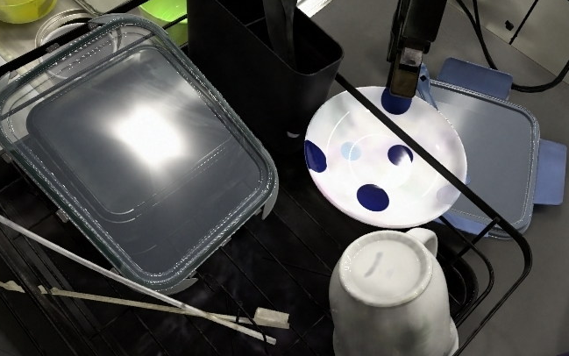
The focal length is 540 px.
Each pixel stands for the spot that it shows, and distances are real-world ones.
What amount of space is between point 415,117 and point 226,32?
7.14 inches

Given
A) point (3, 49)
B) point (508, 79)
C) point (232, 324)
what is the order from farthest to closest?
point (3, 49)
point (508, 79)
point (232, 324)

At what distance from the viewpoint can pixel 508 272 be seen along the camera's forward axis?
515mm

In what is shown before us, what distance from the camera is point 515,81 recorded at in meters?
0.628

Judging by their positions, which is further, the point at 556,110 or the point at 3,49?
the point at 3,49

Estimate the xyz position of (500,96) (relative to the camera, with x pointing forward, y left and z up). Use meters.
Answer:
(0.597, -0.243, 0.091)

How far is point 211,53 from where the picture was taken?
492 millimetres

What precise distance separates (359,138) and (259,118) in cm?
9.4

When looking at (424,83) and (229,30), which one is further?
(424,83)

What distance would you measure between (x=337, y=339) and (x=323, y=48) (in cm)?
23.6

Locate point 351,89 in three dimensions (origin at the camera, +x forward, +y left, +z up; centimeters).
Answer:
(45.5, -5.7, 7.5)

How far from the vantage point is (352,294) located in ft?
1.097

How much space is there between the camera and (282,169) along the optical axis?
0.535m

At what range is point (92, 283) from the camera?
46.9 cm

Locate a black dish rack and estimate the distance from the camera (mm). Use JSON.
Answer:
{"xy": [355, 94], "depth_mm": 454}

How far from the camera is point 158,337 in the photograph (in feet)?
1.486

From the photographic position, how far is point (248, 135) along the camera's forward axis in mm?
447

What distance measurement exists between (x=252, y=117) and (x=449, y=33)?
0.308 metres
